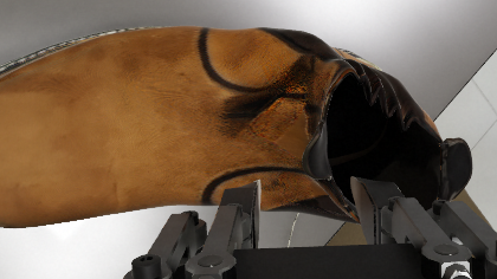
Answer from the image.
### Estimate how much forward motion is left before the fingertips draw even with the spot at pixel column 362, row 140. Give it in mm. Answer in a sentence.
Counting only the direction the gripper points, the spot at pixel column 362, row 140 is ahead of the jaw tips by 134mm.

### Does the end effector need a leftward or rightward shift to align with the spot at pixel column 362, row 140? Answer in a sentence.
To center on the spot at pixel column 362, row 140, the arm must translate right.

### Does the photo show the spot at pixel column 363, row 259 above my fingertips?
No.

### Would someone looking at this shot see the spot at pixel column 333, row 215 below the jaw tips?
Yes.

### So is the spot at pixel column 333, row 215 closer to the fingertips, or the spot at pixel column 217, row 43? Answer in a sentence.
Of the spot at pixel column 333, row 215 and the spot at pixel column 217, row 43, the manipulator's fingertips sit nearer to the spot at pixel column 333, row 215.

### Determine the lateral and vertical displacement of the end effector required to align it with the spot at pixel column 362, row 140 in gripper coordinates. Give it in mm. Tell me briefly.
It's 45mm right and 12mm down in the gripper's frame.

